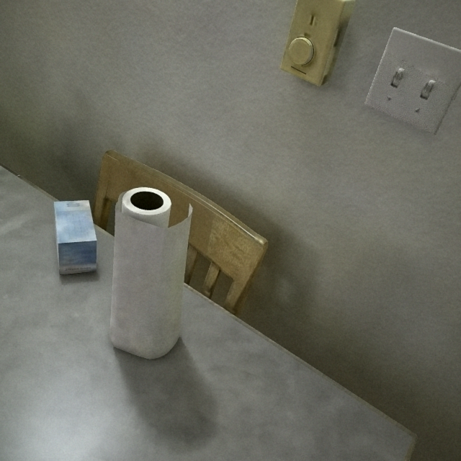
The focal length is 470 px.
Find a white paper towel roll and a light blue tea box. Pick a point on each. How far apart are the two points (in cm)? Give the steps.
White paper towel roll: at (138, 287), depth ≈ 66.9 cm
Light blue tea box: at (71, 251), depth ≈ 84.3 cm
Gap across the image ≈ 16.2 cm
Depth gap = 84.3 - 66.9 = 17.4 cm
Total distance = √(gap across the image² + depth gap²) = √(16.2² + 17.4²) = 23.8 cm
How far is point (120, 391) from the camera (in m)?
0.709
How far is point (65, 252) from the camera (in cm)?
84.0
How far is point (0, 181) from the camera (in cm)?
106.4
